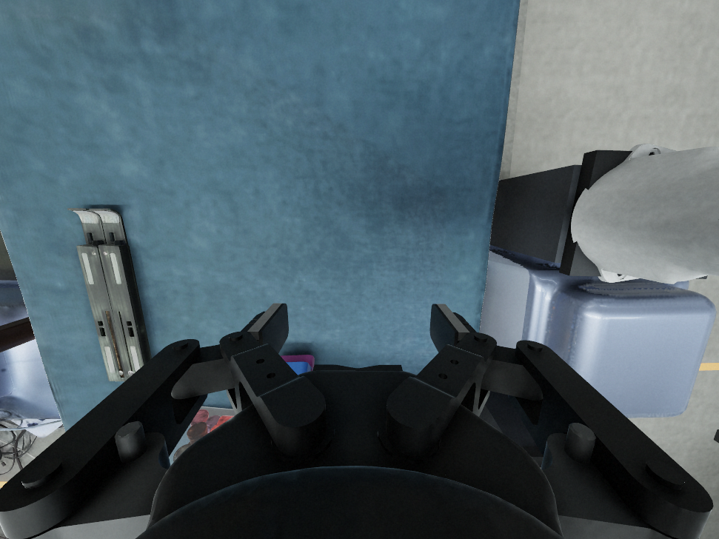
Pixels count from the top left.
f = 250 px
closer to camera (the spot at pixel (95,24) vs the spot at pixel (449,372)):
The spot at pixel (449,372)
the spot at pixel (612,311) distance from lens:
36.1 cm
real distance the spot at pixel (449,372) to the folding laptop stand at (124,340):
50.9 cm
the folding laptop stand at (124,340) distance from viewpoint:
39.0 cm
